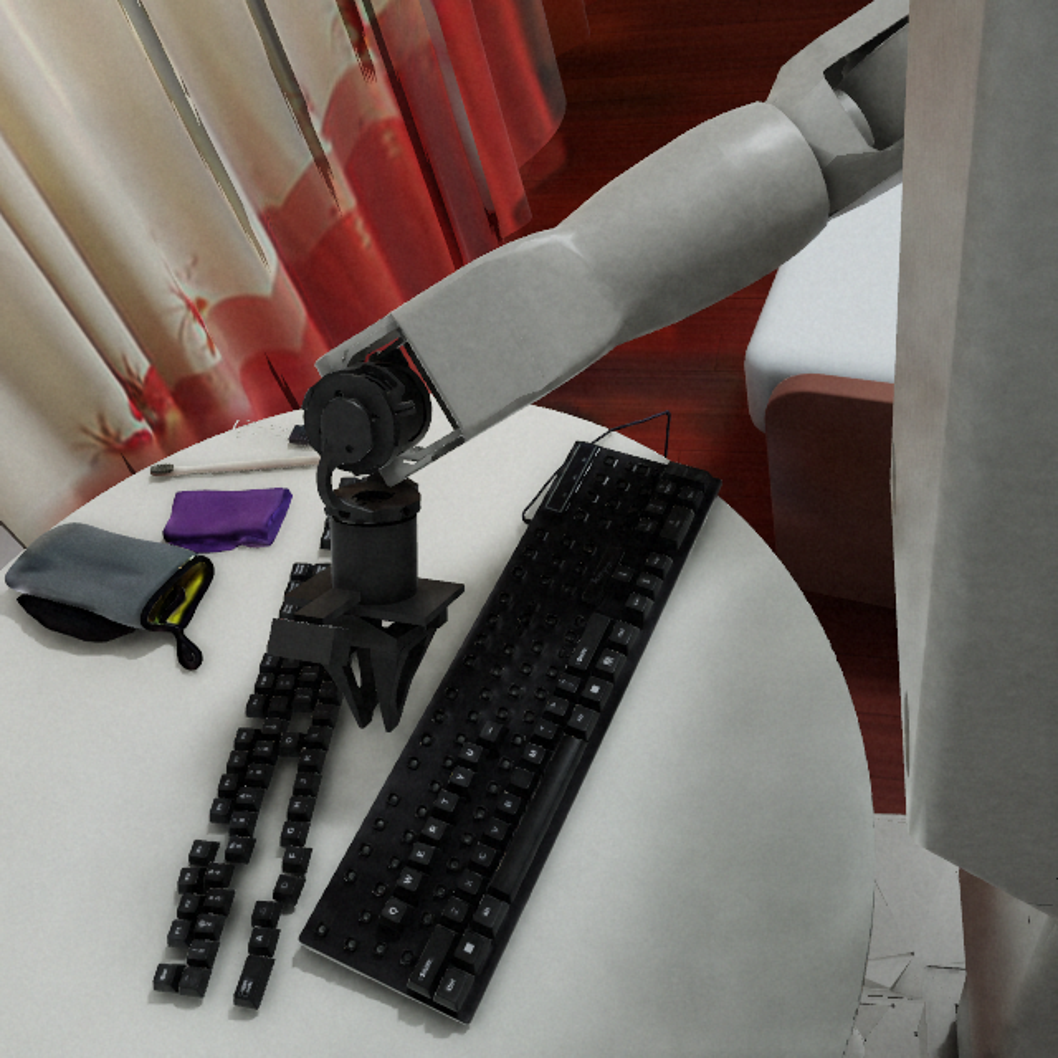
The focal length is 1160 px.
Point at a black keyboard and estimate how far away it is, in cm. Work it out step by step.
Location: (531, 629)
Edges: (382, 985), (638, 456)
Size in pixels = √((638 − 382)² + (985 − 456)²) = 588 px
Physical size ≈ 43.7 cm
Depth = focal length × physical size / size in pixels = 1160 × 43.7 / 588 = 86.2 cm
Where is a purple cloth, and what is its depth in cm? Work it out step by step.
Location: (235, 511)
Edges: (167, 522), (284, 519)
Size in pixels = √((284 − 167)² + (522 − 519)²) = 117 px
Physical size ≈ 10.7 cm
Depth = focal length × physical size / size in pixels = 1160 × 10.7 / 117 = 106.1 cm
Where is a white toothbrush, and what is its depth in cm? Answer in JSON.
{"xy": [255, 465], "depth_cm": 103.7}
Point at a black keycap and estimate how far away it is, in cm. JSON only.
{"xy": [257, 987], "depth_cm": 74.2}
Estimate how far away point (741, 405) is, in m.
1.95
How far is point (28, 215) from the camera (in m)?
1.11
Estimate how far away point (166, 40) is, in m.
1.28
